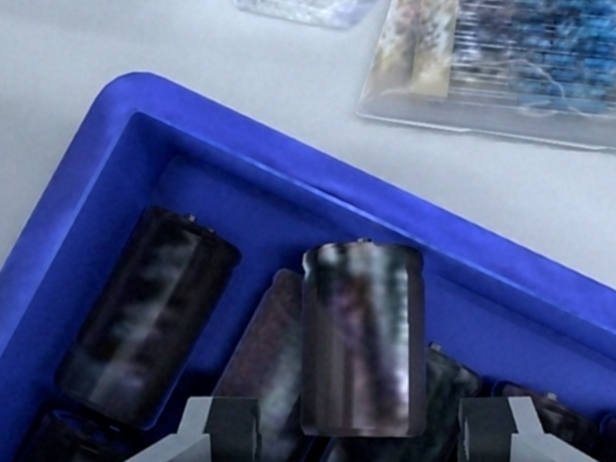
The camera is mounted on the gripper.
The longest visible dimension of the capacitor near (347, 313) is 4.1 centimeters.
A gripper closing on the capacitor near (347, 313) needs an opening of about 2.7 centimeters.
